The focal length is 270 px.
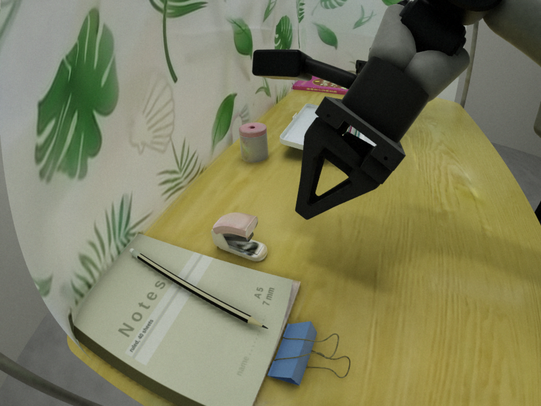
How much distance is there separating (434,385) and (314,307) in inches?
5.44

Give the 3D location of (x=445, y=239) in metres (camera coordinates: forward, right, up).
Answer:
(0.289, 0.226, -0.047)

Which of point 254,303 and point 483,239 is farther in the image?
point 483,239

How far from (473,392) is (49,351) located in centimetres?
143.4

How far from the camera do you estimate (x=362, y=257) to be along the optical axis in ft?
0.92

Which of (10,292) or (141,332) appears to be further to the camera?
(10,292)

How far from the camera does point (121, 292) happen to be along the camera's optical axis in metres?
0.25

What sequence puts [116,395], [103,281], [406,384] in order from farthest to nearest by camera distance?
[116,395]
[103,281]
[406,384]

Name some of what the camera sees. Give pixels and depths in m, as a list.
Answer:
- blue binder clip (294, 356): 0.185 m
- pink mini stapler (237, 226): 0.263 m
- black pencil (158, 267): 0.261 m

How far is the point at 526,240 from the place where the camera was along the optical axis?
26.7 cm

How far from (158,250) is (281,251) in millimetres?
146

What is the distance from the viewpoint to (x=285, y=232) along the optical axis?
318 mm

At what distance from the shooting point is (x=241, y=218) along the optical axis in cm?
27.1

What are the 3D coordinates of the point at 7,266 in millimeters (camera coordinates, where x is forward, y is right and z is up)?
(723, -1139, -273)

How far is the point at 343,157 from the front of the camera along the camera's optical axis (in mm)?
184

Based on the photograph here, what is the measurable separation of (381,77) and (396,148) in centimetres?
5.3

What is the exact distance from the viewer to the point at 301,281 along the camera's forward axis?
262mm

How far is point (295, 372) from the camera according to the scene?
6.83 inches
